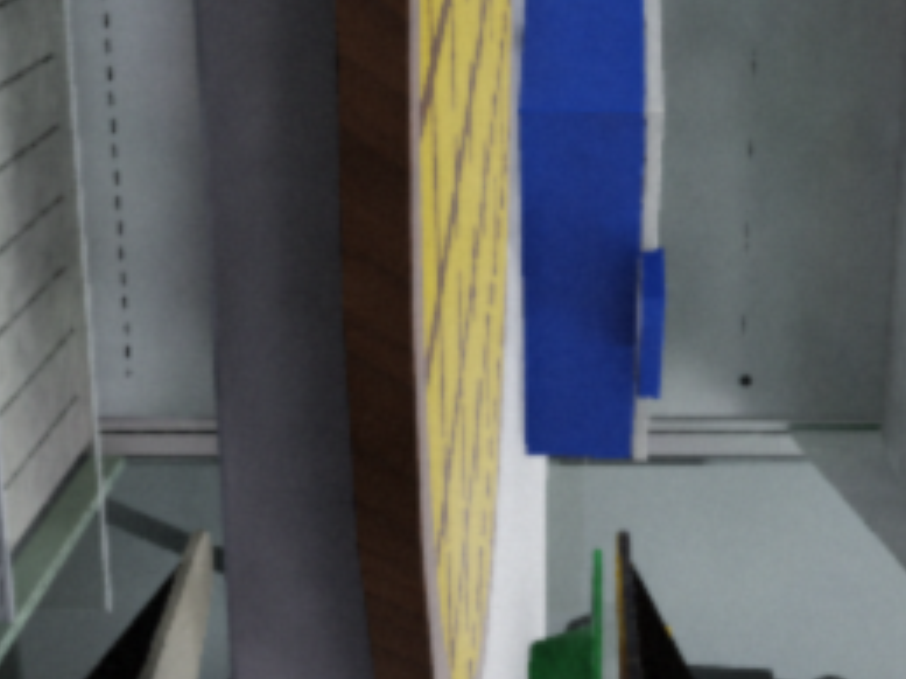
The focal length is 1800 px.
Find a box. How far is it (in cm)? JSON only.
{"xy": [571, 355], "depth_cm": 47.9}
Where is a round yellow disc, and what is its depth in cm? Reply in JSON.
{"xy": [428, 596], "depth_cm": 14.2}
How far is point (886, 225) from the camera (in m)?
1.588
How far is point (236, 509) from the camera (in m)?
0.176
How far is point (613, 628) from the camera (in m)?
0.562
